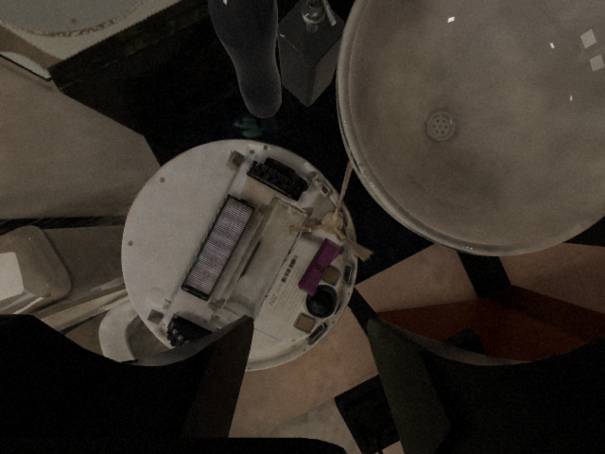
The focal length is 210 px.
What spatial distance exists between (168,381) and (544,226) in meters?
0.44

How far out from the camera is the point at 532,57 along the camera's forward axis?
34.0 cm

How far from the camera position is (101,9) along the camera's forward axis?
202 mm

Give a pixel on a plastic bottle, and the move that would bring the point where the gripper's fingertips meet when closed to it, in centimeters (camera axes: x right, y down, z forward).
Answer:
(236, 22), offset (-6.2, -23.2, 5.9)

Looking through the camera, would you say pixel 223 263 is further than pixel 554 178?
No

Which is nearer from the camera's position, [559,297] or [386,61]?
[386,61]

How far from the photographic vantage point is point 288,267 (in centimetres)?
31.4

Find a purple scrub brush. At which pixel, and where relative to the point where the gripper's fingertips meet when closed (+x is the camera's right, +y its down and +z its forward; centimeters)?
(305, 282), offset (0.0, 2.1, 15.4)

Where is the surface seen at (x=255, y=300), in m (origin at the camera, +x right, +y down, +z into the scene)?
(-0.078, 0.122, 0.356)

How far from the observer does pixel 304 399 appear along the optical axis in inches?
50.01

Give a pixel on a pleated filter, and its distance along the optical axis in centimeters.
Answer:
(214, 256), 29.9 centimeters

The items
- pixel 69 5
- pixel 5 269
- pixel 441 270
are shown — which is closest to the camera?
pixel 69 5

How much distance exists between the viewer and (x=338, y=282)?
0.32 m

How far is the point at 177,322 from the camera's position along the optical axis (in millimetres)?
302

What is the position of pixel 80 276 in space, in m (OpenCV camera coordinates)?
(-0.479, 0.107, 0.461)

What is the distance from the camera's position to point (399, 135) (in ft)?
1.19

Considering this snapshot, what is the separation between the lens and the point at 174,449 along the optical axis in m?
0.02

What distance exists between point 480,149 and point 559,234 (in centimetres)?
17.7

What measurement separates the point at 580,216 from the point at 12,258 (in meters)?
0.93

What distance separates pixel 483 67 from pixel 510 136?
12.5cm
